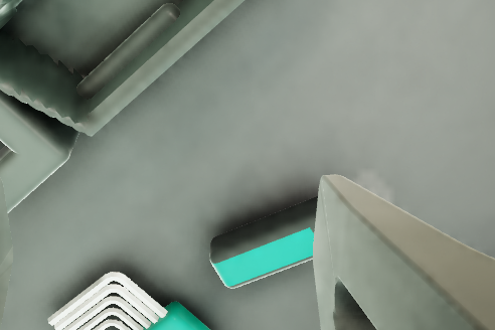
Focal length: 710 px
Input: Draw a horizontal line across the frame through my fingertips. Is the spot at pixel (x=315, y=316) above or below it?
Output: below
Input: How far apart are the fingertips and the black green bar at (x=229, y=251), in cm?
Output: 10.5
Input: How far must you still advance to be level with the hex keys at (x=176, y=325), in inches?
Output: 3.1
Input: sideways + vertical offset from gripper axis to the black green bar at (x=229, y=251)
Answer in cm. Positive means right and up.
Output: [+1.4, -7.0]
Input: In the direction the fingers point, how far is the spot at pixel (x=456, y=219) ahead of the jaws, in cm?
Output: 8.6
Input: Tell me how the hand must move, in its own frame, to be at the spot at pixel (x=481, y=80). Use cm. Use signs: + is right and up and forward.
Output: [+7.9, -2.2, +8.8]
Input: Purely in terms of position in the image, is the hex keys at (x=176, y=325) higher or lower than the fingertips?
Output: lower
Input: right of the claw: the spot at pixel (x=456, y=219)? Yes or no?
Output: yes
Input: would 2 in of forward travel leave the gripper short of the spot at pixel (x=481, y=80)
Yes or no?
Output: yes
